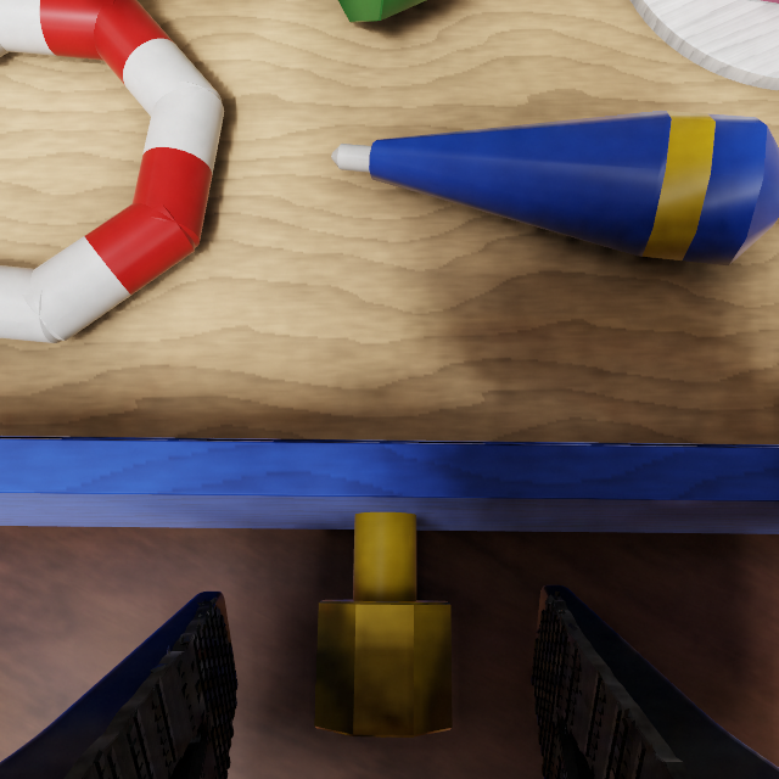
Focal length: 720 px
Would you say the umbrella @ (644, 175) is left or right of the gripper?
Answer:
right
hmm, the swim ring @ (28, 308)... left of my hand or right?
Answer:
left
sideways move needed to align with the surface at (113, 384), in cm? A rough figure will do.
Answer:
left: 5 cm
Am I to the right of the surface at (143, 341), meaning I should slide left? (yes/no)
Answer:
yes
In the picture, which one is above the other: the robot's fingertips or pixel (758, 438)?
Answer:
pixel (758, 438)
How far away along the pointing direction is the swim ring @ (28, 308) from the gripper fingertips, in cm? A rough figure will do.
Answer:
5 cm
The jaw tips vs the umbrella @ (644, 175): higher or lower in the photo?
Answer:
lower
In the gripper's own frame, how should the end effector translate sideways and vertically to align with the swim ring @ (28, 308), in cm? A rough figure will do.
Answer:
left: 6 cm and up: 3 cm
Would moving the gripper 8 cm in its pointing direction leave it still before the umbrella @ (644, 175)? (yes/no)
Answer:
no
